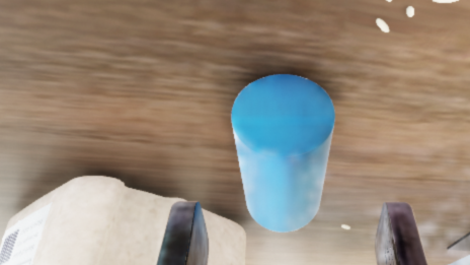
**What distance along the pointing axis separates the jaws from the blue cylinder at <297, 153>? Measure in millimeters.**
roughly 10 millimetres

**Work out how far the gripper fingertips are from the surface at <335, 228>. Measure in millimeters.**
roughly 134 millimetres

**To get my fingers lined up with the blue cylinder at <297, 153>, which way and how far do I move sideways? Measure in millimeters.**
2 millimetres to the right

